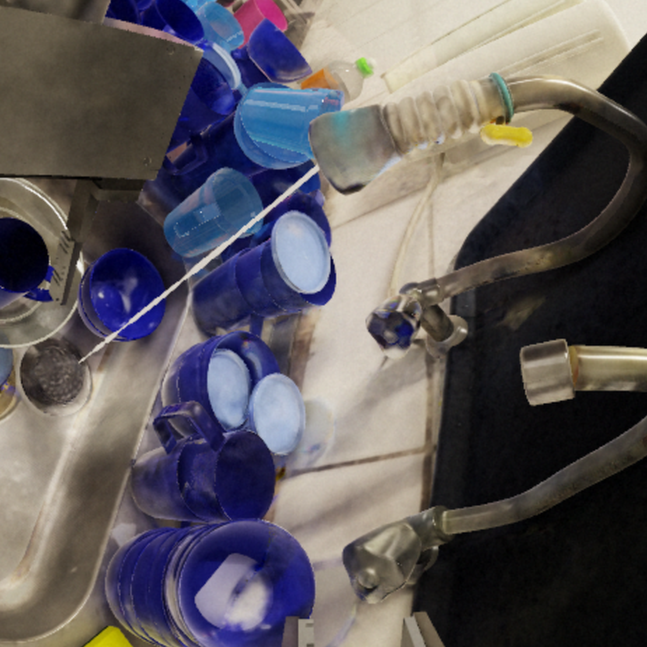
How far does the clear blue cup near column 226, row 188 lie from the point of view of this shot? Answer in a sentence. The camera sees the clear blue cup near column 226, row 188 at a depth of 60.0 cm.
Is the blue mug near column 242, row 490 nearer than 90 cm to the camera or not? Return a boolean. True
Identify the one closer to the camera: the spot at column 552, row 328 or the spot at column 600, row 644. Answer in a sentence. Depth-wise, of the spot at column 552, row 328 and the spot at column 600, row 644, the nearer is the spot at column 600, row 644.
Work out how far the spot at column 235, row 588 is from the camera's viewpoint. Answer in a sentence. Looking through the camera, the spot at column 235, row 588 is about 38.3 cm away.
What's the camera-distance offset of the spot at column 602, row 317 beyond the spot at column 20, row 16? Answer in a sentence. The depth of the spot at column 602, row 317 exceeds that of the spot at column 20, row 16 by 16.0 cm.
